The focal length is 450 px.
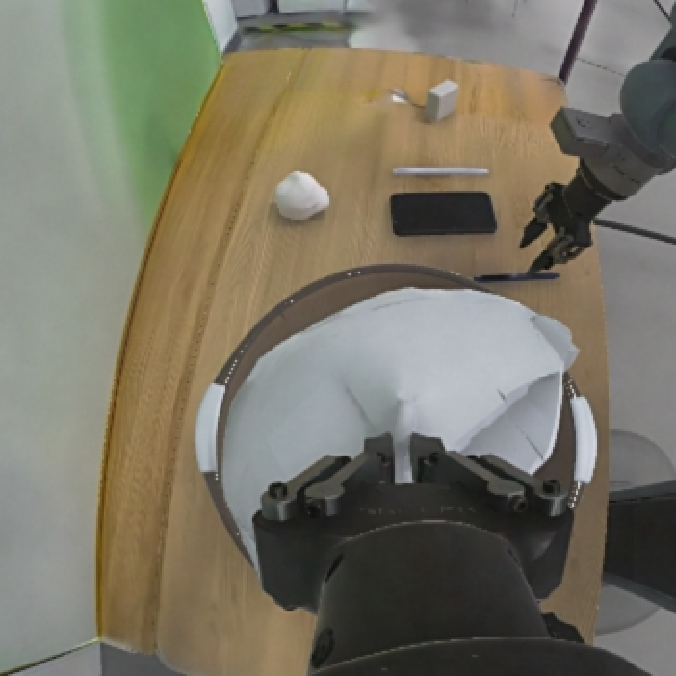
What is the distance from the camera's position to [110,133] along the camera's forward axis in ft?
1.83

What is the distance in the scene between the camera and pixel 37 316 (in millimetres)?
448

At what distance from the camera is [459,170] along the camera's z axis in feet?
2.28

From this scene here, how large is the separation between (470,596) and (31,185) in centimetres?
56.5

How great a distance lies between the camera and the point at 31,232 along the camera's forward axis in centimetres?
42.8

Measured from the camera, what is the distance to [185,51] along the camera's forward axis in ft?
2.38

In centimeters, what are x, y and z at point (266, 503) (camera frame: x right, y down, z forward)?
(-2.0, 4.4, 11.3)

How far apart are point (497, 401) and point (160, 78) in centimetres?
77.2

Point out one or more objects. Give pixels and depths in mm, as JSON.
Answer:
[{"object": "black phone", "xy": [428, 218], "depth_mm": 657}]

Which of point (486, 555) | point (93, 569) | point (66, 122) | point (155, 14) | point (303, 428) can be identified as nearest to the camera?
point (486, 555)

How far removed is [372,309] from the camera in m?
0.32

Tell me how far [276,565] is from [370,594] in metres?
0.05

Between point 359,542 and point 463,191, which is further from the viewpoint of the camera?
point 463,191

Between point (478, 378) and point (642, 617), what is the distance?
1.10 meters

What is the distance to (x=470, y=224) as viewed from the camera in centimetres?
64.7

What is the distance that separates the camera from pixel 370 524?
110 millimetres

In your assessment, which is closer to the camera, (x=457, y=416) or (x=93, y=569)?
(x=457, y=416)

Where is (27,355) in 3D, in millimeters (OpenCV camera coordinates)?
(-359, 10, 431)
